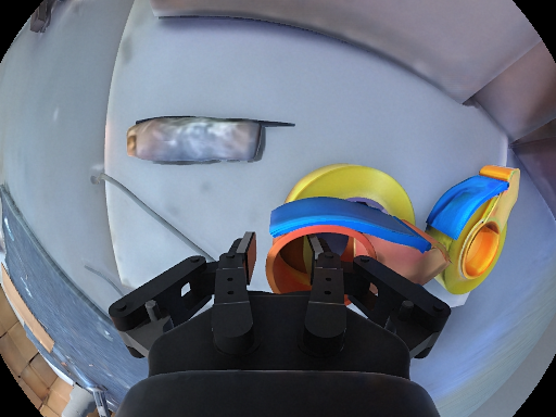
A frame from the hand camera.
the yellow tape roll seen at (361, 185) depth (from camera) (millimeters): 173
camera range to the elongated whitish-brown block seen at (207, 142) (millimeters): 193
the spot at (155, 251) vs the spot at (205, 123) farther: spot at (155, 251)
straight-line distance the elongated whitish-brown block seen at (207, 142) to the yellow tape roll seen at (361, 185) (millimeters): 145
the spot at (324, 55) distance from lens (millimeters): 183
